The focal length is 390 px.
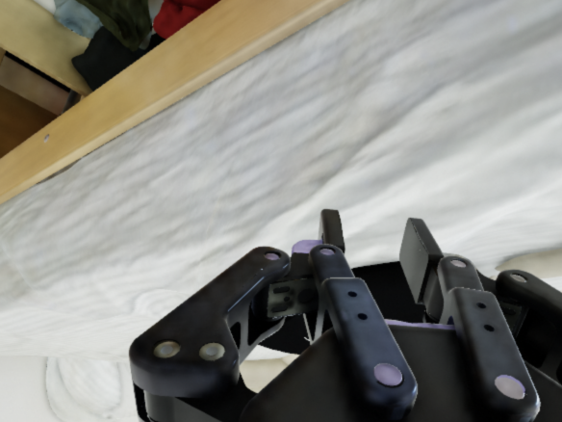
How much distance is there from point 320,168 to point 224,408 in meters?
0.265

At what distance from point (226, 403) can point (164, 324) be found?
0.078 feet

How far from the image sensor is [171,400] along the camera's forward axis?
8.4 centimetres

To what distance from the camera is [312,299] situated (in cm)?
12.8

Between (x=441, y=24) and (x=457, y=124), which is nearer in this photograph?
(x=457, y=124)

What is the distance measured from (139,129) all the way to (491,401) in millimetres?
561

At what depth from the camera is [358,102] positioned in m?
0.322

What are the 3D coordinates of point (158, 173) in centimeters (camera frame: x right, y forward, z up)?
(-14.5, 47.4, 4.3)

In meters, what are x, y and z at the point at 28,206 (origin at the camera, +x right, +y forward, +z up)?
(-0.430, 0.689, 0.006)

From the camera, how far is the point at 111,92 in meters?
0.619

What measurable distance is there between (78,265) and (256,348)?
59.5 cm

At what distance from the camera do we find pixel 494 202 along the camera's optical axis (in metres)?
0.259

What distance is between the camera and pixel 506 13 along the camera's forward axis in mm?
270

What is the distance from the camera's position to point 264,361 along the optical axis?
1337mm

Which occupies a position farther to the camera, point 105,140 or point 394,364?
point 105,140

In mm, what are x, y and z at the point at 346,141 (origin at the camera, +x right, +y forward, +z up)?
(55, 319, 57)

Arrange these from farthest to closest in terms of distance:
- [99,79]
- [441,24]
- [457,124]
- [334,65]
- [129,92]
1. [99,79]
2. [129,92]
3. [334,65]
4. [441,24]
5. [457,124]

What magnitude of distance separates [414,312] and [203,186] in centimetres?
24.5

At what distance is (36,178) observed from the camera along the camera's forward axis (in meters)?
0.710

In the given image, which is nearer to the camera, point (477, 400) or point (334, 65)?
point (477, 400)

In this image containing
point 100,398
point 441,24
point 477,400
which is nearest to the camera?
point 477,400

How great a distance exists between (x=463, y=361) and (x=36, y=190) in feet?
2.570

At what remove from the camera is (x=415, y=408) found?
0.249 ft
